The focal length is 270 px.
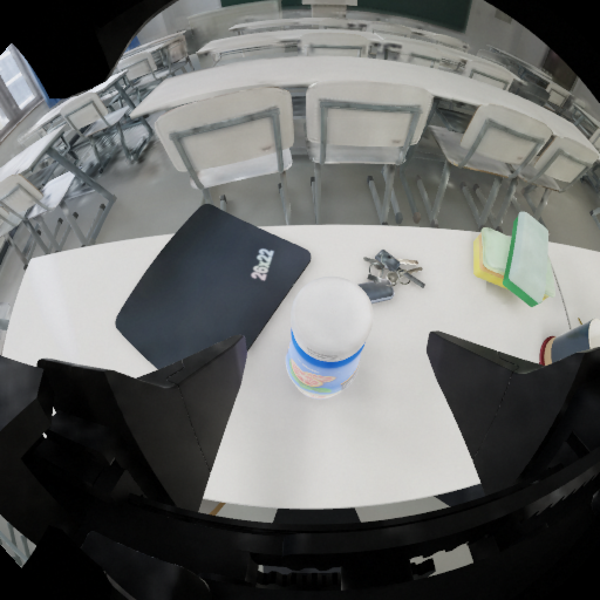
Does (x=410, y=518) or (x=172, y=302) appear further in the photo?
(x=172, y=302)

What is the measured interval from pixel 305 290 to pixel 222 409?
0.227 feet

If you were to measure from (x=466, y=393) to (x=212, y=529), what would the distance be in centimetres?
8.5

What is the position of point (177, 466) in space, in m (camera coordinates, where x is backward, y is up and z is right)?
(-0.055, -0.043, -0.032)

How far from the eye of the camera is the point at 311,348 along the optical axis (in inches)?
4.73

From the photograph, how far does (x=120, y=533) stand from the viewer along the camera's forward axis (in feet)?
0.088

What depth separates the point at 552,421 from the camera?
38 millimetres

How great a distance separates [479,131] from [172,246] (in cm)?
116.3

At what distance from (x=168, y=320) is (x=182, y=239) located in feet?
0.461

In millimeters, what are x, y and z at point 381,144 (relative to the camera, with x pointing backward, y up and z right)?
(-860, 588, 309)

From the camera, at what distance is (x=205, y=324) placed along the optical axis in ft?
1.134

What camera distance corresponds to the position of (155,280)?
14.83 inches

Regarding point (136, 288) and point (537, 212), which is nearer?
point (136, 288)

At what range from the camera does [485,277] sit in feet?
1.151

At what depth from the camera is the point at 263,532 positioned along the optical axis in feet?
0.111

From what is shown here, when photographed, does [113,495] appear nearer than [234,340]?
Yes

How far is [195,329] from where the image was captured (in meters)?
0.343
